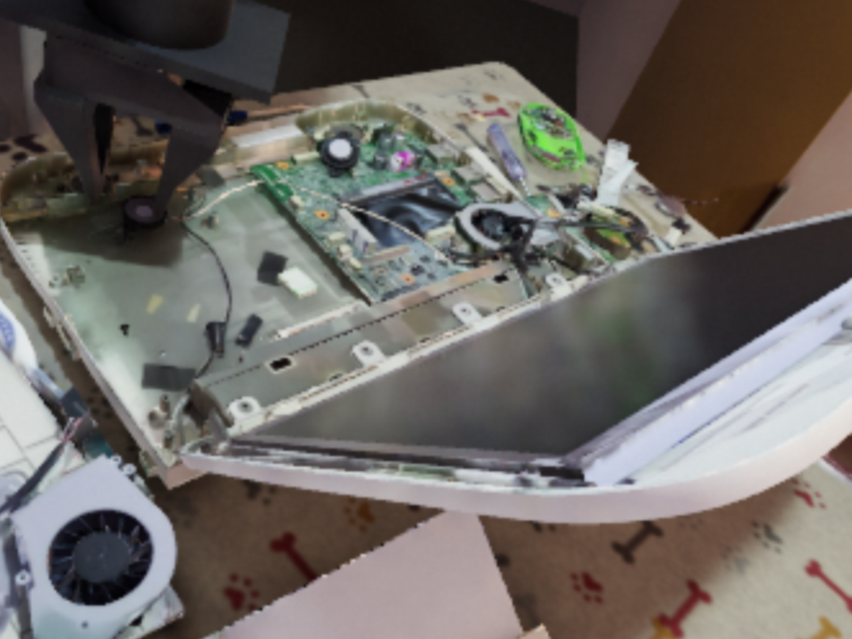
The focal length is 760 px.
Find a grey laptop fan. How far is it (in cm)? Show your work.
Location: (70, 588)
Edges: (28, 603), (164, 512)
Apparent size = √((164 − 28)² + (603 − 512)²) = 164 px
Real size ≈ 4.9 cm
Distance = focal length × real size / apparent size = 760 × 4.9 / 164 = 22.7 cm
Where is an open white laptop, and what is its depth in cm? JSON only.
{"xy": [467, 377], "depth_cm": 23.3}
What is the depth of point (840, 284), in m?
0.195
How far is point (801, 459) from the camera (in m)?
0.116
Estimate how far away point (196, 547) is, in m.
0.279
